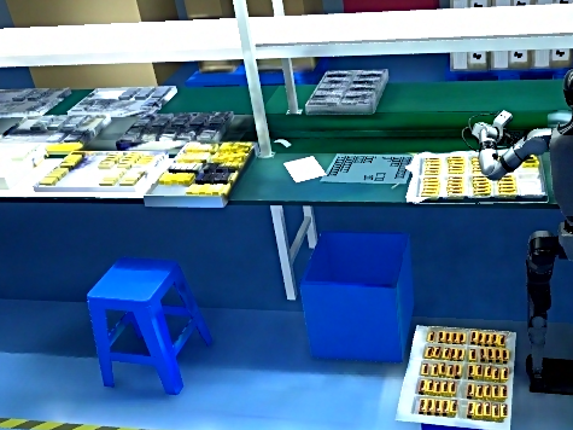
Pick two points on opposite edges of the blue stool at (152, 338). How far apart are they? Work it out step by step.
True span ≈ 53.4 cm
Edge pixels: (138, 258), (161, 383)
Span in pixels = √((161 − 138)² + (383 − 258)²) = 127 px
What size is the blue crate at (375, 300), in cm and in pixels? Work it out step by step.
True span ≈ 55.9 cm
Edge pixels: (354, 359), (358, 232)
Span in pixels = √((358 − 354)² + (359 − 232)²) = 127 px
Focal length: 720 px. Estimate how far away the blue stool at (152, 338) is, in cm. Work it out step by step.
Depth = focal length × true span ÷ span in pixels = 720 × 53.4 ÷ 127 = 302.7 cm
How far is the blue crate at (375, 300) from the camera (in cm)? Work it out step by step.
Depth = focal length × true span ÷ span in pixels = 720 × 55.9 ÷ 127 = 316.9 cm
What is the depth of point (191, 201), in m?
2.78
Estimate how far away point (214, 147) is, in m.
3.11
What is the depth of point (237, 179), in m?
2.90
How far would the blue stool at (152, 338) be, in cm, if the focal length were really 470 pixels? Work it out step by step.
Depth = focal length × true span ÷ span in pixels = 470 × 53.4 ÷ 127 = 197.6 cm
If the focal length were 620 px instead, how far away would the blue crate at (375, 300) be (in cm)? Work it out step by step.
Depth = focal length × true span ÷ span in pixels = 620 × 55.9 ÷ 127 = 272.9 cm
